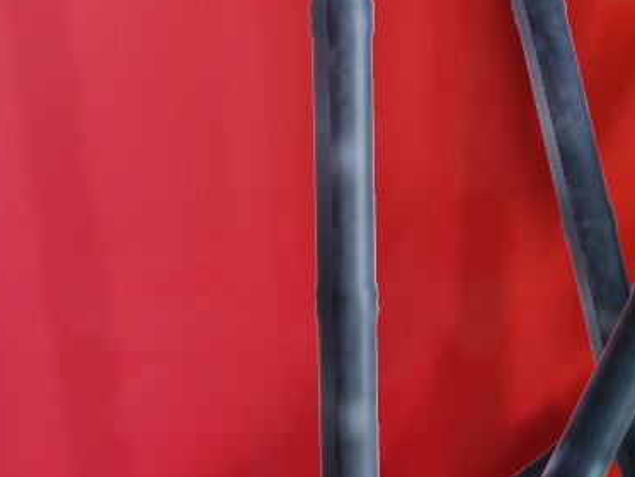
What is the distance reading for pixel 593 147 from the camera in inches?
10.76

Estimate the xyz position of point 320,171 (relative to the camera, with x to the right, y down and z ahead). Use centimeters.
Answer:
(0.0, -1.2, 21.2)

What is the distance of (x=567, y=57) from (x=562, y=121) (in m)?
0.015

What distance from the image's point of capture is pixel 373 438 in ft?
0.710

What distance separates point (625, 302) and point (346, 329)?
0.084 metres

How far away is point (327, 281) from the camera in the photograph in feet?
0.697

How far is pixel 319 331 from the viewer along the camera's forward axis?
21.6cm

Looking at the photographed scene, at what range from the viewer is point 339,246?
0.211m

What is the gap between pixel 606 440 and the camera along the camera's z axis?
0.251 meters

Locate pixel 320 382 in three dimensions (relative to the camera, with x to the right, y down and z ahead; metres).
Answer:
(0.000, 0.027, 0.216)

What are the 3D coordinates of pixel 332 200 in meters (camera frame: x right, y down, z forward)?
(0.002, -0.007, 0.210)

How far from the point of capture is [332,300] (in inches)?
8.34

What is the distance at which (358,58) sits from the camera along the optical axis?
0.209 metres

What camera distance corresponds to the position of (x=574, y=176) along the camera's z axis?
0.890 feet

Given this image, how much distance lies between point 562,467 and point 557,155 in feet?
0.233

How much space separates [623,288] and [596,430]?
0.035 metres
